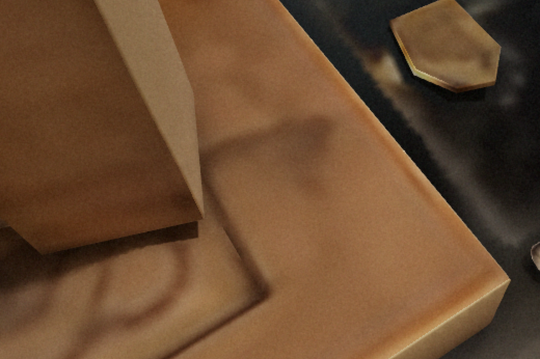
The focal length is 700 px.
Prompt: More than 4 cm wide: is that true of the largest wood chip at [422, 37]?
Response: No.

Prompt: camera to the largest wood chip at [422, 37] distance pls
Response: 23.0 cm.

